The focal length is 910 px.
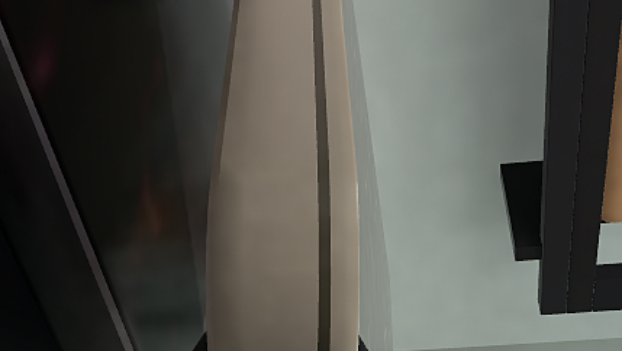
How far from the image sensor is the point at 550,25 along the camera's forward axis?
0.681 m

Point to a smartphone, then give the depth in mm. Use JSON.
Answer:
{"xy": [289, 232], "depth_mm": 63}

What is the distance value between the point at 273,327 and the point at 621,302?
2.931 ft

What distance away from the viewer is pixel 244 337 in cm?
6.3

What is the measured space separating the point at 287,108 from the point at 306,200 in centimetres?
1.1

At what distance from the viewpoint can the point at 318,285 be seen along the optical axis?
0.063 m

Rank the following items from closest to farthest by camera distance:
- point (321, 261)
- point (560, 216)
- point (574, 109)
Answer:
point (321, 261) < point (574, 109) < point (560, 216)

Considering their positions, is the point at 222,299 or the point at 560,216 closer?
the point at 222,299

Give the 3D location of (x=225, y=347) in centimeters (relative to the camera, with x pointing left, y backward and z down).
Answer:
(0.6, -6.5, 1.2)

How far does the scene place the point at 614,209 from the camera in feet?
2.738

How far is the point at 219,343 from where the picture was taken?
0.065 meters

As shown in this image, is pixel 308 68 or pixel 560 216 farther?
pixel 560 216

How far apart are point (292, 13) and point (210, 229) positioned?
28mm

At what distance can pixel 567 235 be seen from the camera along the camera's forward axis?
829 millimetres

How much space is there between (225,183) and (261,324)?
1.0 cm

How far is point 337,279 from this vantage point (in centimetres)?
6.3

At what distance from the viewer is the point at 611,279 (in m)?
0.871

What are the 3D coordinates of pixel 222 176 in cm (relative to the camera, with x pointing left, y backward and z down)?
(0.6, -6.7, 0.0)
